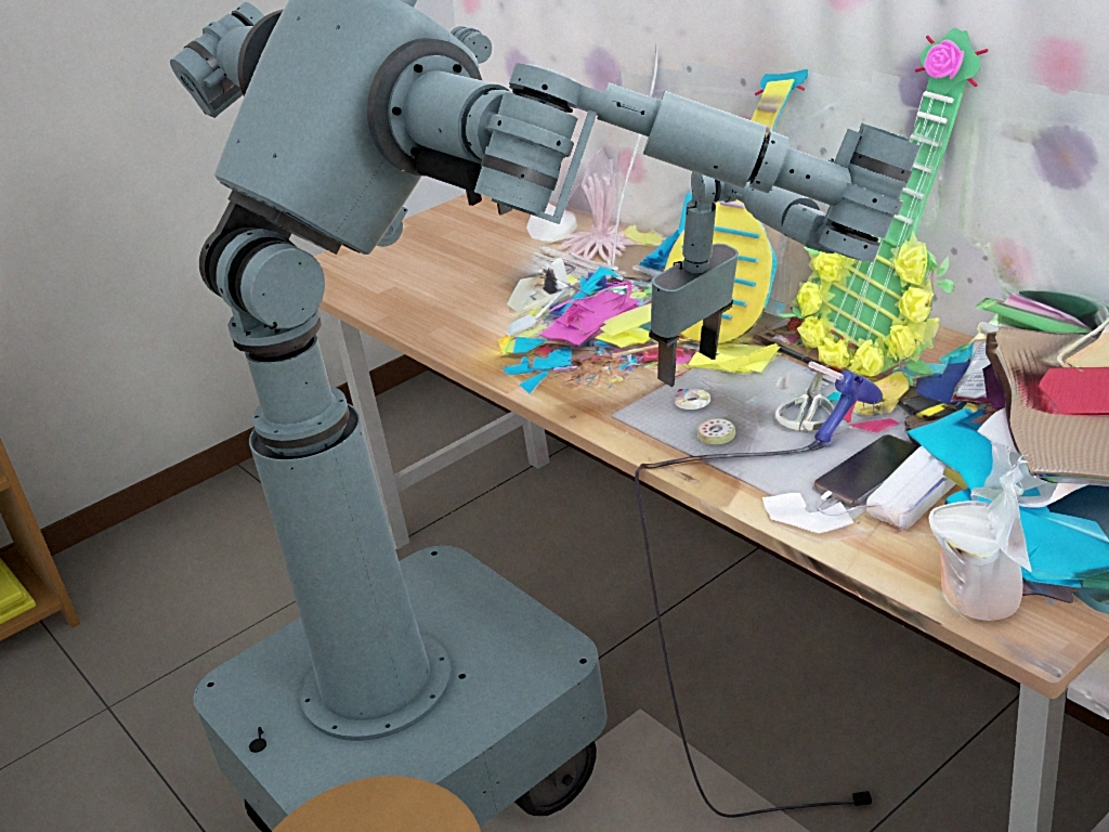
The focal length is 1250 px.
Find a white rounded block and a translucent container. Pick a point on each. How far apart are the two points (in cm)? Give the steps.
White rounded block: at (929, 484), depth ≈ 164.1 cm
Translucent container: at (983, 535), depth ≈ 141.0 cm
Gap in the image plane ≈ 4.6 cm
Depth gap = 164.1 − 141.0 = 23.1 cm
Straight-line distance = √(gap in the image plane² + depth gap²) = √(4.6² + 23.1²) = 23.6 cm
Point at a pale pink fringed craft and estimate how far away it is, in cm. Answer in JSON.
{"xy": [595, 174], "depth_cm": 247.5}
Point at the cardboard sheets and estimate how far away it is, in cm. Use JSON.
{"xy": [1040, 423], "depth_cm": 156.1}
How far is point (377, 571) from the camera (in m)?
1.87
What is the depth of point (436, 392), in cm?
360.6
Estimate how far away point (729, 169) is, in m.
1.38
